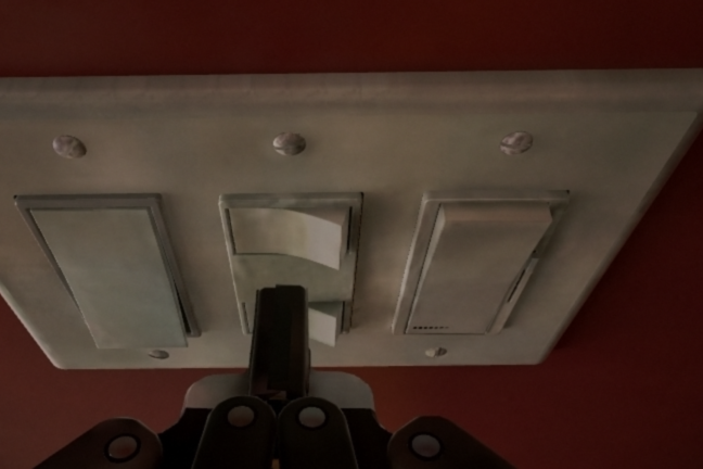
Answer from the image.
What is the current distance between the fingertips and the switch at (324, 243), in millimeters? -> 20
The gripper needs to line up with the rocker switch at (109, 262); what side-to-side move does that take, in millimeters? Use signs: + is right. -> -44
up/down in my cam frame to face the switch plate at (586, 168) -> up
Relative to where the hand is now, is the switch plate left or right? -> right
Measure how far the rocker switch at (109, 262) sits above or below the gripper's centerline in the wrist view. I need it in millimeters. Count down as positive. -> -7
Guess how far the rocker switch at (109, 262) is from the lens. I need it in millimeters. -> 159
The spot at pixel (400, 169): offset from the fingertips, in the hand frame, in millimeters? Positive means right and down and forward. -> +26, -36, +5
